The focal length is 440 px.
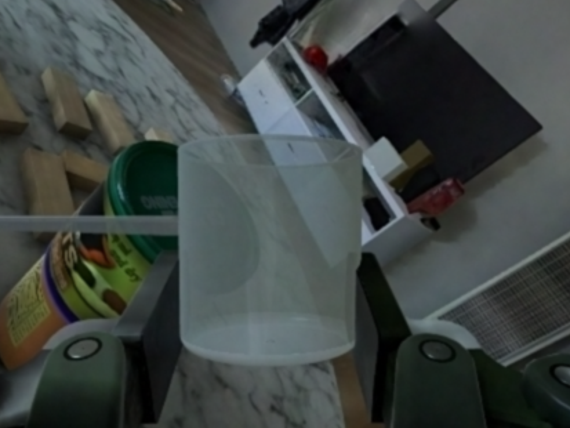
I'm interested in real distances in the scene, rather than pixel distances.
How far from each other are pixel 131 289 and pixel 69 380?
136 mm

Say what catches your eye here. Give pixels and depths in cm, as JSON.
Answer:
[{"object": "wooden block", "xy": [40, 196], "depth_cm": 30.2}, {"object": "white scooper", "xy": [282, 235], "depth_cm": 8.9}]

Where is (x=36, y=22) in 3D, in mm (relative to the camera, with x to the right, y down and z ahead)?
(-266, -204, 467)

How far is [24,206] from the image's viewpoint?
1.004ft

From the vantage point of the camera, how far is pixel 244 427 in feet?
1.093

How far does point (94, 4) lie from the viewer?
607 mm

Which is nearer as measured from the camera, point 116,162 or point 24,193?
point 116,162

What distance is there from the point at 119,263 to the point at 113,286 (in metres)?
0.013

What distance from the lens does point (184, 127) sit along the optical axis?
1.904 feet

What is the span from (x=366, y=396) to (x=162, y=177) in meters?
0.157

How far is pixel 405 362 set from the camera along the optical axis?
6.7 cm

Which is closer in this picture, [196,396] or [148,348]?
[148,348]

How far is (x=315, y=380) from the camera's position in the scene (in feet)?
1.458

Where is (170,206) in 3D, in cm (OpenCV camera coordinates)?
(-5.4, -0.4, 20.5)

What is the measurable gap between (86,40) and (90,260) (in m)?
0.429

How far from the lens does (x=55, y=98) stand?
1.282 ft

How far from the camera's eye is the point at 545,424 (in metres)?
0.062

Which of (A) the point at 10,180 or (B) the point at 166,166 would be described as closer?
(B) the point at 166,166
